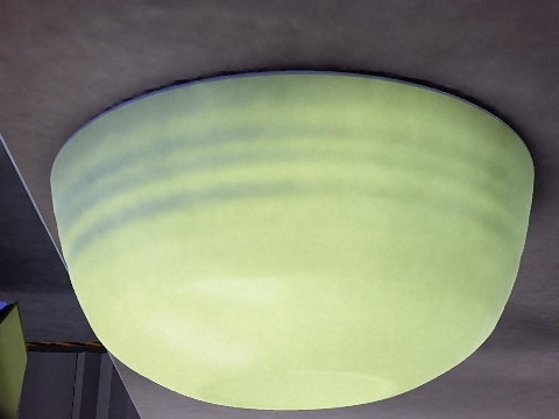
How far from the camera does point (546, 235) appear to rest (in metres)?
0.265

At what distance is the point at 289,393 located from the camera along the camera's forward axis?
0.217m

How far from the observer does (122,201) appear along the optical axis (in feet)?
0.595

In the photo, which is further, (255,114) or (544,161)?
(544,161)

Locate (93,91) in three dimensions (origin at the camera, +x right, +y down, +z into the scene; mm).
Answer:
(-42, -26, 182)

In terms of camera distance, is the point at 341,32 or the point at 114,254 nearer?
the point at 341,32

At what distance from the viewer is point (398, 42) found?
0.165 meters

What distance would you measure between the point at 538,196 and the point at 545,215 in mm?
16

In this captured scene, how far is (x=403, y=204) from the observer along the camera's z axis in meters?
0.172

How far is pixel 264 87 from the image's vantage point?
171 mm

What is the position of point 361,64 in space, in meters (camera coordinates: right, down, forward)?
(0.018, -0.031, 0.173)

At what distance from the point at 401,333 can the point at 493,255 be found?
2.9 cm

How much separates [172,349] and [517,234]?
8.9 centimetres

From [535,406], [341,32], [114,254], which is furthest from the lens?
[535,406]

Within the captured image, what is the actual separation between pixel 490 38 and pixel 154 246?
8.4 cm

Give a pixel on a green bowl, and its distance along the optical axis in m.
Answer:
[182, 200], 0.173 m

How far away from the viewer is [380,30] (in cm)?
16.2

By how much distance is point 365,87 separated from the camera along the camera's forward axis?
0.566 ft
